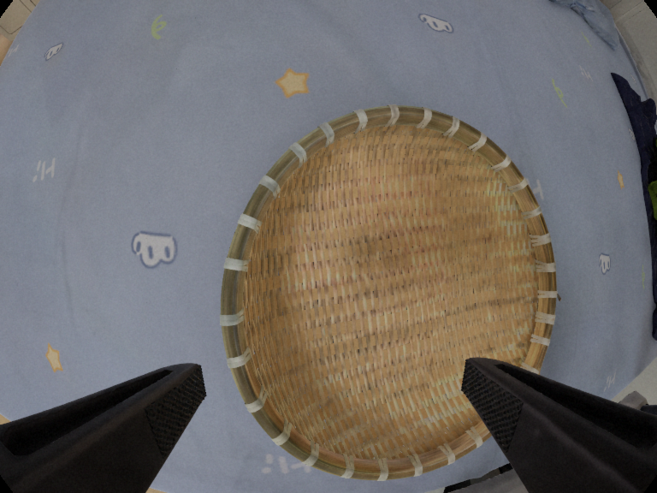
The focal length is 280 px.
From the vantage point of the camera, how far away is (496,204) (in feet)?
0.753

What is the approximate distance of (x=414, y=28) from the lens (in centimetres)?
26.6

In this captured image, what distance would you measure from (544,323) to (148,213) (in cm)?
37.9

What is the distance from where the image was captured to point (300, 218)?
218 millimetres

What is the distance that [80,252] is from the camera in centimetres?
21.1

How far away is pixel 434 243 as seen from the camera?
248mm

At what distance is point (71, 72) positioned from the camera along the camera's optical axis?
0.212 meters

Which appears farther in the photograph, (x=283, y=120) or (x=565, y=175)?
(x=565, y=175)

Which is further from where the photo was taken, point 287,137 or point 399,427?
point 287,137

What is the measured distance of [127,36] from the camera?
22.4cm

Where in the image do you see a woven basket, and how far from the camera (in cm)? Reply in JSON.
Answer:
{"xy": [463, 443], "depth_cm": 16.3}

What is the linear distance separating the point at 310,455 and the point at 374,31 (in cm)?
41.8

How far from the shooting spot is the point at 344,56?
25.3 cm

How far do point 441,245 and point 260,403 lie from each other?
0.676 feet

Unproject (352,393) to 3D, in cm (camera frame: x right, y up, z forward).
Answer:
(2.1, -13.0, 22.0)

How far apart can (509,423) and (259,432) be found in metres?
0.260

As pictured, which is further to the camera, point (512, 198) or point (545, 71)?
point (545, 71)

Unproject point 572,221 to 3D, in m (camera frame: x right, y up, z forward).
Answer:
(0.346, 0.036, 0.281)
